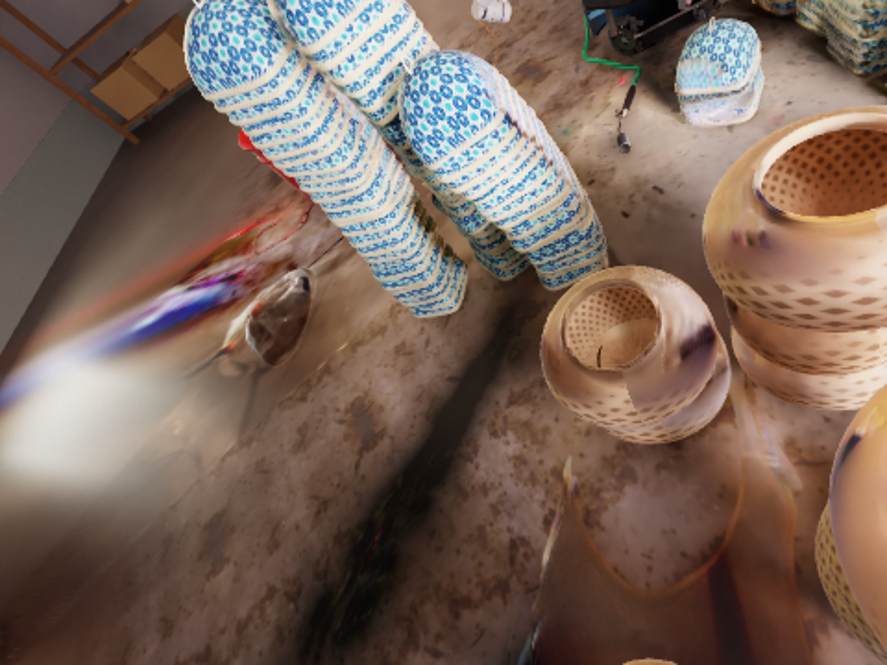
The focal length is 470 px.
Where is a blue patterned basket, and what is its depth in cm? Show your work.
Location: (701, 65)
Edges: (681, 54), (753, 63)
Size in pixels = √((753 − 681)² + (63 − 54)²) = 73 px
Actual size ≈ 20.2 cm
Distance = focal length × actual size ÷ size in pixels = 470 × 20.2 ÷ 73 = 130.1 cm
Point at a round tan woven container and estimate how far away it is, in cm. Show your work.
Location: (786, 224)
Edges: (836, 109), (880, 328)
Size in pixels = √((880 − 836)² + (328 − 109)²) = 223 px
Actual size ≈ 31.2 cm
Distance = focal length × actual size ÷ size in pixels = 470 × 31.2 ÷ 223 = 65.8 cm
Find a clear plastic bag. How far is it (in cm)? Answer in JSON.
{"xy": [274, 338], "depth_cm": 199.9}
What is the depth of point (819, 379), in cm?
90.2
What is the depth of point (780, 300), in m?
0.639
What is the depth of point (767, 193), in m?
0.836
